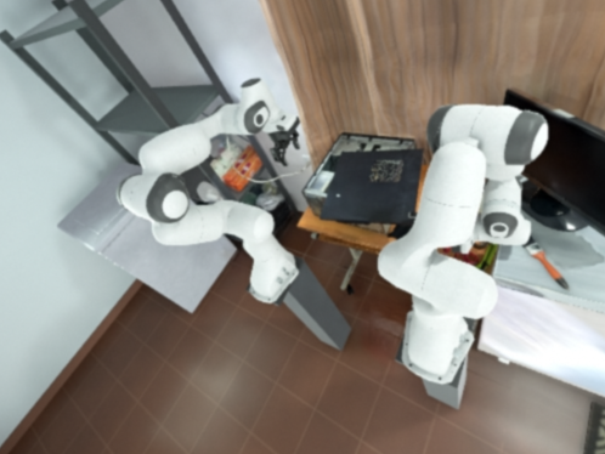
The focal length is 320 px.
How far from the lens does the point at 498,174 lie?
75.4 centimetres

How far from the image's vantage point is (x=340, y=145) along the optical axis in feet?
5.04

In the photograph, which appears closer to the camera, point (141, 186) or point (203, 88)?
point (141, 186)

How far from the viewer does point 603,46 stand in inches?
31.13

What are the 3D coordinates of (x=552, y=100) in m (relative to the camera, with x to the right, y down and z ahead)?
(0.783, -0.403, 0.985)

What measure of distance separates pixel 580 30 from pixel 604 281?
681 mm

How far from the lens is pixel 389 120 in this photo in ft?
4.44

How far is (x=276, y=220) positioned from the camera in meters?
2.33

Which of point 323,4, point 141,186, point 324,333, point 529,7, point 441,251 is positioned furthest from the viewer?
point 324,333

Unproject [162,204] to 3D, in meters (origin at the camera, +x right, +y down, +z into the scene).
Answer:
(-0.320, -0.054, 0.715)

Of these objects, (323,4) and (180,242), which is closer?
(180,242)

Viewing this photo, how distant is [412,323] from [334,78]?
39.43 inches

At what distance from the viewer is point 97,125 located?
1956 mm

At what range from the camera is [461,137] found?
624mm

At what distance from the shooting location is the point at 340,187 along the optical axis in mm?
1352

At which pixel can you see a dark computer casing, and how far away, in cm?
(386,209), 120.8 cm

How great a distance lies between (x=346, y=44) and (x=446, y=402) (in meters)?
1.65

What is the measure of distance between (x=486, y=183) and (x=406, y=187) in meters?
0.30
